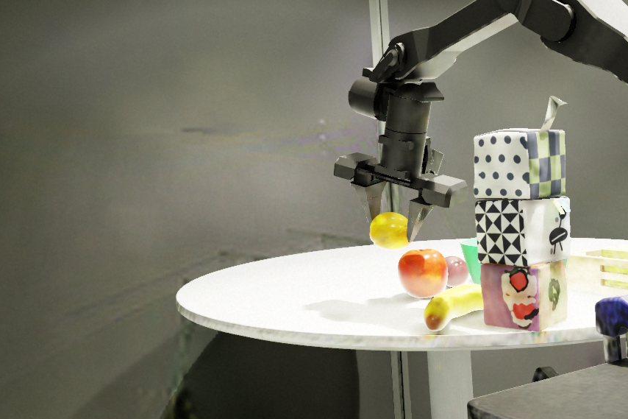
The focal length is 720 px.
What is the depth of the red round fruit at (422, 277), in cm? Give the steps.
Actual size ~ 7.4 cm
Endpoints: (422, 249), (422, 298)
Size in the image = 298 - 249 = 49 px
Distance from the camera = focal length * actual size / size in the image = 720 * 7.4 / 49 = 108.7 cm
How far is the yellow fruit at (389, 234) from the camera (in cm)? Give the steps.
Actual size ~ 5.5 cm
Endpoints: (385, 212), (393, 251)
Size in the image = sqrt((393 - 385)**2 + (251 - 212)**2) = 40 px
Distance from the camera = focal length * actual size / size in the image = 720 * 5.5 / 40 = 99.0 cm
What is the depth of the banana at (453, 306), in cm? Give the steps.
Actual size ~ 3.8 cm
Endpoints: (445, 290), (458, 316)
Size in the image = sqrt((458 - 445)**2 + (316 - 290)**2) = 29 px
Distance from the camera = focal length * actual size / size in the image = 720 * 3.8 / 29 = 94.3 cm
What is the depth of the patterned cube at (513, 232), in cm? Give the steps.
Actual size ~ 10.8 cm
Endpoints: (477, 235), (569, 229)
Size in the image = sqrt((569 - 477)**2 + (235 - 229)**2) = 92 px
Distance from the camera = focal length * actual size / size in the image = 720 * 10.8 / 92 = 84.5 cm
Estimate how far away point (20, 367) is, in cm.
156.1
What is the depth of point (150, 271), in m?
1.68
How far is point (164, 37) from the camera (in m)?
1.67
